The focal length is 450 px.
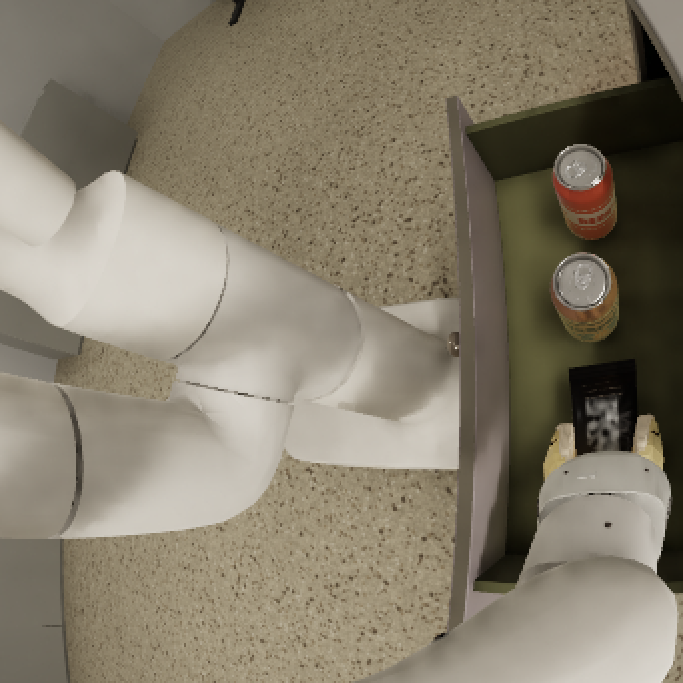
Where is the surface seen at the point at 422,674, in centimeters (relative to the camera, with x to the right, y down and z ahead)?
(2.5, 10.8, 11.5)

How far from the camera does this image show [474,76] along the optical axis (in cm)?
132.3

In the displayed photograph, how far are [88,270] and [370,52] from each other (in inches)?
74.10

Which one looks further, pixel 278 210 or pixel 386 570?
pixel 278 210

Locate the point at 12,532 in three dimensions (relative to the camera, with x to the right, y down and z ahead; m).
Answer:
(-0.197, 0.122, 0.203)

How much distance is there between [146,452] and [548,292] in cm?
44.3

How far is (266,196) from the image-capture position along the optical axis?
1.806 metres

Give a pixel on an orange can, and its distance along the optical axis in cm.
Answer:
(584, 304), 34.9 cm

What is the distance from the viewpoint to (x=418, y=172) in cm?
137.4

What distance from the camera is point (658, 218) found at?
1.346ft

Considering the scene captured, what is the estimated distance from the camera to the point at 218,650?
4.556ft

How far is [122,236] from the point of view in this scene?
0.897 feet

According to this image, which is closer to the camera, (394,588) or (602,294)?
(602,294)

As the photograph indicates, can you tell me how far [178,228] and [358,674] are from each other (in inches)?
52.55

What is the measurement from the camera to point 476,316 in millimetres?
400

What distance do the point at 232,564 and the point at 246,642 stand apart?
30.3 centimetres

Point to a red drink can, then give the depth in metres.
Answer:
(586,218), 0.405 metres

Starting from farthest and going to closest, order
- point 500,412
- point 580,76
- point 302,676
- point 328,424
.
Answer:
point 302,676 → point 580,76 → point 328,424 → point 500,412

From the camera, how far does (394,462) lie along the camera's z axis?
2.866 ft
